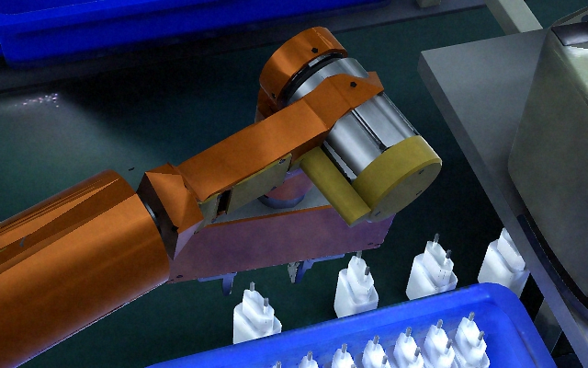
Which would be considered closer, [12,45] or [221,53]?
[12,45]

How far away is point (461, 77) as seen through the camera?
92.9cm

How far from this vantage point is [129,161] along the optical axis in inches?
40.41

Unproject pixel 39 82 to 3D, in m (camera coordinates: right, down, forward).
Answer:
(-0.266, -0.106, 1.082)

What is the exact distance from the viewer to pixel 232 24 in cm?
113.5

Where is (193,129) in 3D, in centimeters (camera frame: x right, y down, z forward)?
(-10.3, -5.6, 105.9)

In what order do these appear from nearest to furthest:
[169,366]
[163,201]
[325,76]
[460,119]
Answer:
[163,201], [325,76], [169,366], [460,119]

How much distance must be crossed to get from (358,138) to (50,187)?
0.564 meters

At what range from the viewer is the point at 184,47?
1129mm

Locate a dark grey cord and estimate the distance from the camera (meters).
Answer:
(568, 297), 0.769 meters

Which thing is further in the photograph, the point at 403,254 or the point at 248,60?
the point at 248,60

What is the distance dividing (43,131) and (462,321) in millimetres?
474

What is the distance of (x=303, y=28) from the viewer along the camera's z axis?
45.64 inches

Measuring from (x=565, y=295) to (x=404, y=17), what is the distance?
0.501 m

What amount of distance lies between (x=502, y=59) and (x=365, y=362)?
0.318m

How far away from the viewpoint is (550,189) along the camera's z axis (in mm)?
775

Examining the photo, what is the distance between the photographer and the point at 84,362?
0.880 meters

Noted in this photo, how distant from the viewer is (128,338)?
89.8 cm
